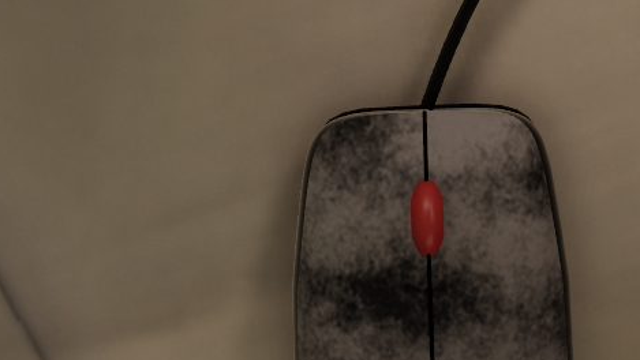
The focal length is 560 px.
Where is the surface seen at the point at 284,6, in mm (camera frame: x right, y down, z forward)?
(-6, -37, 128)

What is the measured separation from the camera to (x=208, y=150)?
13.7 centimetres

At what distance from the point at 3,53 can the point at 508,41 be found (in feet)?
0.364

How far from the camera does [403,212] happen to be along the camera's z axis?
0.102 m

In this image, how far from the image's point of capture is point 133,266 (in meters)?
0.146

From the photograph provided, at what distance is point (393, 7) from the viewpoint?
0.123 meters

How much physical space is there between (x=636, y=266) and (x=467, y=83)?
60mm

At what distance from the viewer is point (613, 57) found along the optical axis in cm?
11.4

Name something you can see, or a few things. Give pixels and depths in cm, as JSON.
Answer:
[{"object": "computer mouse", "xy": [426, 289], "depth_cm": 9.9}]

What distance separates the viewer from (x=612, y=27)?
0.113 metres

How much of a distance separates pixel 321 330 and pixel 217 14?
0.073 meters

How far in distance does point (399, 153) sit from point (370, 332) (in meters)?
0.034

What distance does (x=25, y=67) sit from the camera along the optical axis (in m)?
0.143

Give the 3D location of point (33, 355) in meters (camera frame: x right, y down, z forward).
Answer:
(-0.068, 0.044, 0.155)

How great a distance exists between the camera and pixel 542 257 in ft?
0.317
